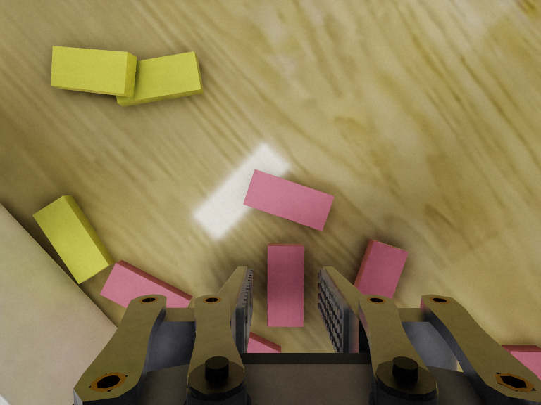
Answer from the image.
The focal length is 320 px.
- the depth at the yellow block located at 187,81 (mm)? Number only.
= 168
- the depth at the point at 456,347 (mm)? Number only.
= 75
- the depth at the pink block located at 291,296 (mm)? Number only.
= 175
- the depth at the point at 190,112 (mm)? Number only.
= 177
